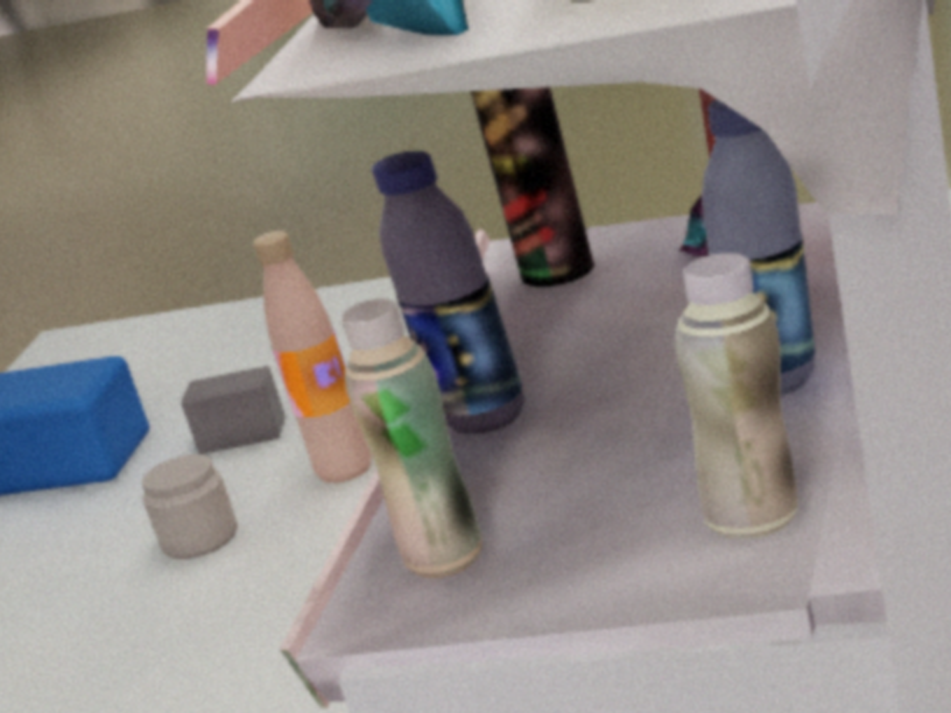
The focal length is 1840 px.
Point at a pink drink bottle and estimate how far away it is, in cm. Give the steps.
Location: (329, 432)
Endpoints: (277, 263), (349, 479)
Size in the image = sqrt((349 - 277)^2 + (479 - 263)^2) = 228 px
True size: about 20.9 cm
Distance = focal length * true size / size in the image = 1840 * 20.9 / 228 = 168.7 cm
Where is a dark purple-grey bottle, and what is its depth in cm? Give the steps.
Location: (476, 366)
Endpoints: (411, 193), (490, 430)
Size in the image = sqrt((490 - 411)^2 + (430 - 193)^2) = 250 px
True size: about 18.0 cm
Distance = focal length * true size / size in the image = 1840 * 18.0 / 250 = 132.5 cm
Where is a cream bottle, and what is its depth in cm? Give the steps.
Location: (709, 362)
Endpoints: (692, 424), (782, 410)
Size in the image = sqrt((782 - 692)^2 + (424 - 410)^2) = 91 px
True size: about 5.4 cm
Distance = focal length * true size / size in the image = 1840 * 5.4 / 91 = 109.2 cm
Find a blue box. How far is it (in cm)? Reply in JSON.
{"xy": [73, 439], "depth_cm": 176.3}
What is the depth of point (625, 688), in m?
1.07
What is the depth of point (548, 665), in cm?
106.6
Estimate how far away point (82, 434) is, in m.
1.76
